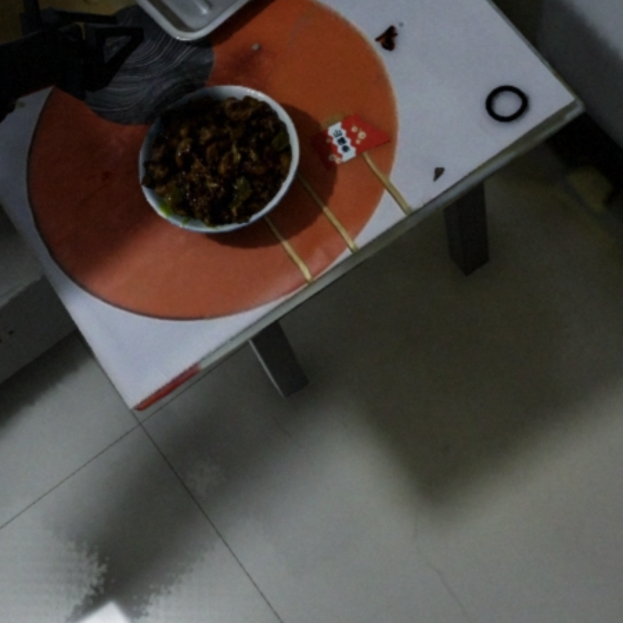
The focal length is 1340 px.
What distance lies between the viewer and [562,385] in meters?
1.935

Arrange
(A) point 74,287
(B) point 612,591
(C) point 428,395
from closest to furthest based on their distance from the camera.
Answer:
1. (A) point 74,287
2. (B) point 612,591
3. (C) point 428,395

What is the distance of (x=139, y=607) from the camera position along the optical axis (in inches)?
75.29

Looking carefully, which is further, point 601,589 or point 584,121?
point 584,121

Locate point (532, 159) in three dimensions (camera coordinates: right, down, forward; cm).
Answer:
(33.9, -23.3, 206.9)

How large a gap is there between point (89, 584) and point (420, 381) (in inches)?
22.33

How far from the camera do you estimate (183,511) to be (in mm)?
1953

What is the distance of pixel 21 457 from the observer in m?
2.022

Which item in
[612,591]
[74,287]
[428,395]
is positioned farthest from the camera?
[428,395]

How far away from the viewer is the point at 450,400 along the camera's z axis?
1952 mm

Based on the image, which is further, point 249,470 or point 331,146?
point 249,470

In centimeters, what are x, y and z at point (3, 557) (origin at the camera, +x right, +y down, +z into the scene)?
(-45.7, 36.5, 197.0)

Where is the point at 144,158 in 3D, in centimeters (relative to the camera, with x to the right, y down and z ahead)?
(-18.5, -17.0, 148.2)

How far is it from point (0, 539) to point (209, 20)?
0.859 metres

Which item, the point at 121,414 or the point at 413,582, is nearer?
the point at 413,582

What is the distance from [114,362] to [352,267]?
280 mm

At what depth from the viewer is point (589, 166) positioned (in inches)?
80.73

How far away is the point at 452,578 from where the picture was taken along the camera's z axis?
1861 mm

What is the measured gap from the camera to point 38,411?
2.044 metres

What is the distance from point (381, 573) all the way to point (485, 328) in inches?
15.43

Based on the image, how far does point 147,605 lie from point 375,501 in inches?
14.19

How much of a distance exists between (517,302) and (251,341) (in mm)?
454

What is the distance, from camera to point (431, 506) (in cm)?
190.2
